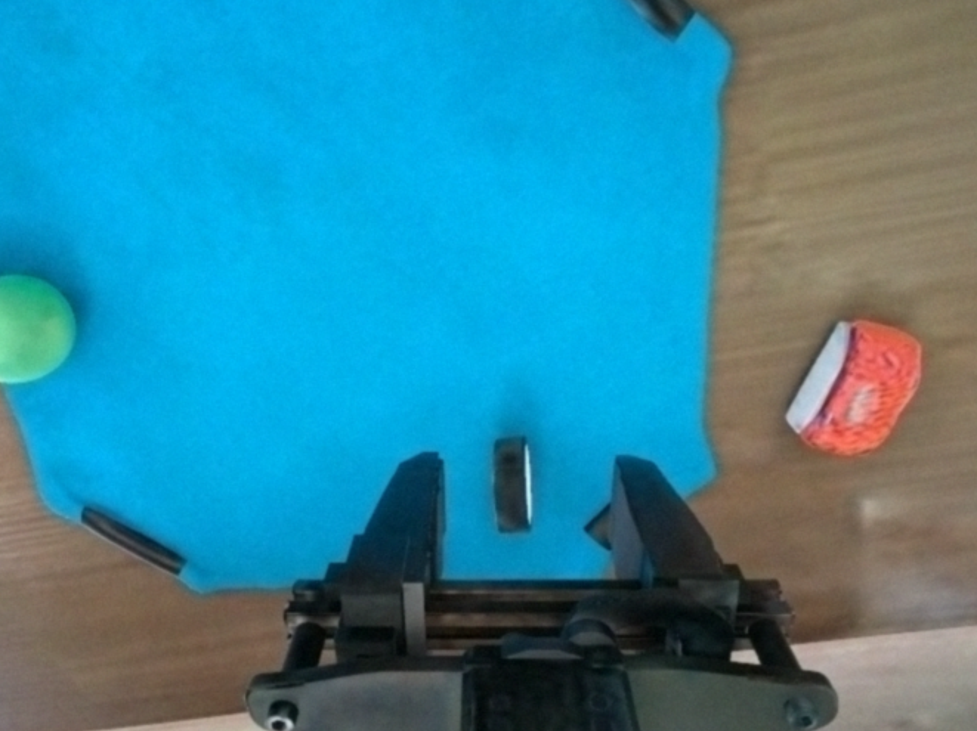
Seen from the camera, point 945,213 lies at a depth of 26.2 cm.
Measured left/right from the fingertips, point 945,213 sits 16.3 cm right.
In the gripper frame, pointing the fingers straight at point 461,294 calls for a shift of 2.0 cm left and 1.8 cm up.
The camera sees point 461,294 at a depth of 27.6 cm.
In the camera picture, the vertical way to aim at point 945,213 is up.
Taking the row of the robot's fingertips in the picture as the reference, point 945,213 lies above it.
